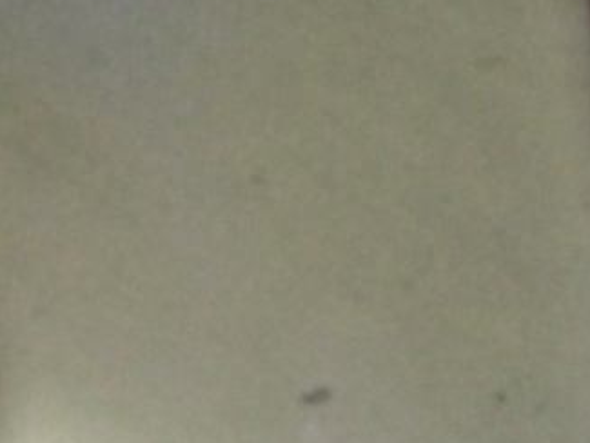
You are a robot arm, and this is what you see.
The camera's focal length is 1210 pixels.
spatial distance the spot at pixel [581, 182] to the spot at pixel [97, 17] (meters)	0.138
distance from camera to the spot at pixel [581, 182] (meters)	0.335
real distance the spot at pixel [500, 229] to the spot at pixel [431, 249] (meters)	0.021
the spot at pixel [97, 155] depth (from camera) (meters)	0.306
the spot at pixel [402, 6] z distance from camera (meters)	0.342
